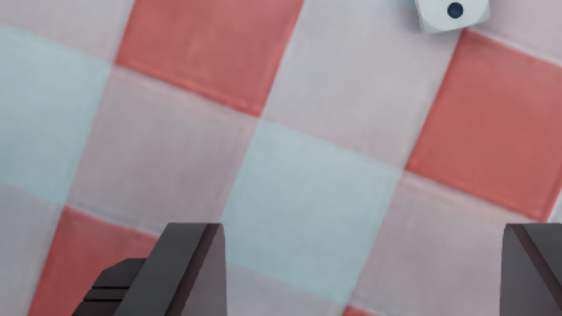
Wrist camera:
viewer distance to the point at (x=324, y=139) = 28.5 cm.
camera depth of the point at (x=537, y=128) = 27.9 cm.
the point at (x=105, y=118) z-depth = 28.7 cm.
